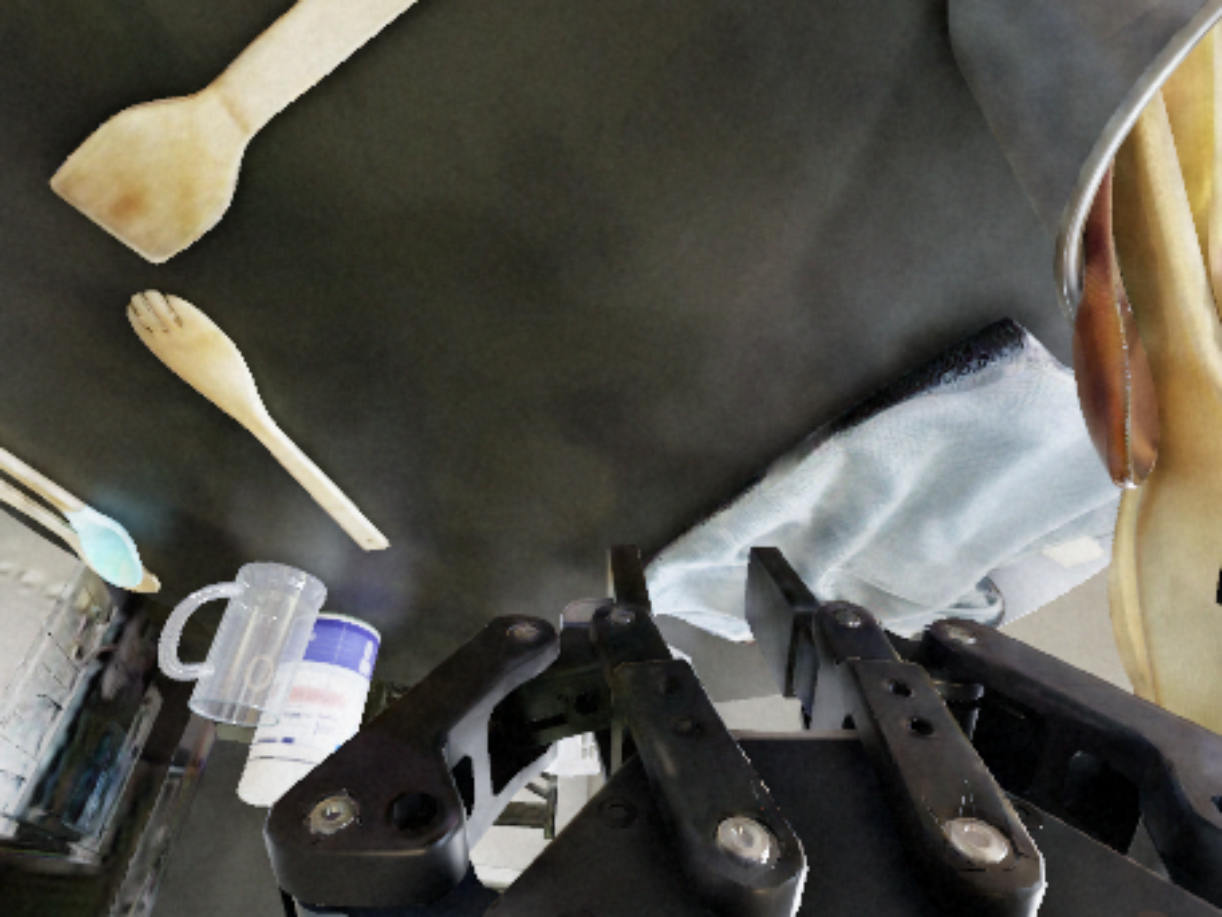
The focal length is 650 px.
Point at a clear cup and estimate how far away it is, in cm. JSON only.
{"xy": [253, 685], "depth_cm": 62.9}
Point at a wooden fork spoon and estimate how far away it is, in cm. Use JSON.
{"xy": [188, 349], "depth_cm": 43.3}
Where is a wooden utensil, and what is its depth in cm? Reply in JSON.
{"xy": [1209, 124], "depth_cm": 18.2}
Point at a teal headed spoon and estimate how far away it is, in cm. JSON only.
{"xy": [108, 540], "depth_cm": 66.4}
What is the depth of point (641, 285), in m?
0.377
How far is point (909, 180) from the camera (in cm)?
31.7
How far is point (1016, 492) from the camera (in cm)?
48.4
